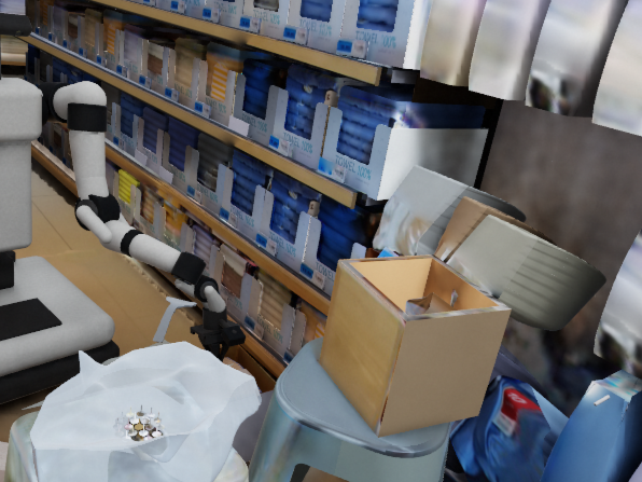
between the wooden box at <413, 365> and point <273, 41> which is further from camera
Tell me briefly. Probably point <273, 41>.
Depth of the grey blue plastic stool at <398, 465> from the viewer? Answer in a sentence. I'd estimate 88 centimeters.
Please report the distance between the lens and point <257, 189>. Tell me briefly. Roughly 166 centimeters.
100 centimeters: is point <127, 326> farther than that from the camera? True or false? true
